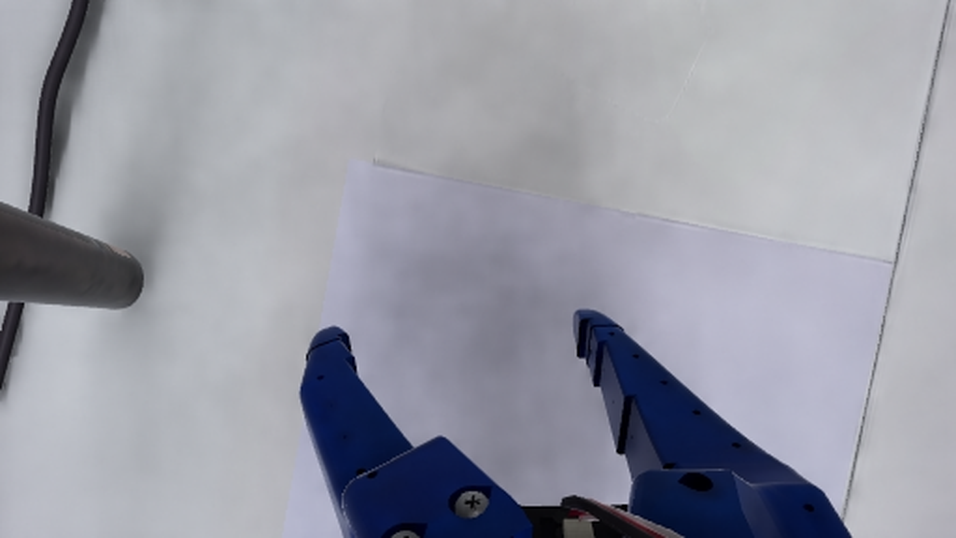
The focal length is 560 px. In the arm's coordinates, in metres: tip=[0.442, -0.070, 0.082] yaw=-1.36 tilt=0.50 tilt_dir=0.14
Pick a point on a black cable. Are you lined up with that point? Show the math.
Black cable: pixel (49, 107)
Spot straight below the gripper: (505, 298)
Error right in the image ≈ -0.157 m
Error up in the image ≈ 0.067 m
Image right, in the arm's axes = (cos(yaw), sin(yaw)) = (cos(-1.36), sin(-1.36)) = (0.209, -0.978)
Image up, in the arm's axes = (-sin(yaw), cos(yaw)) = (0.978, 0.209)
Move = error right * image right + error up * image up = -0.157 * (0.209, -0.978) + 0.067 * (0.978, 0.209) = (0.033, 0.168) m
Goal = tip + move = (0.442, -0.070) + (0.033, 0.168) = (0.475, 0.098) m
Distance to move = sqrt(0.033^2 + 0.168^2) = 0.171 m
Lined up (within 0.02 m)? 0.171 >= 0.02, so no
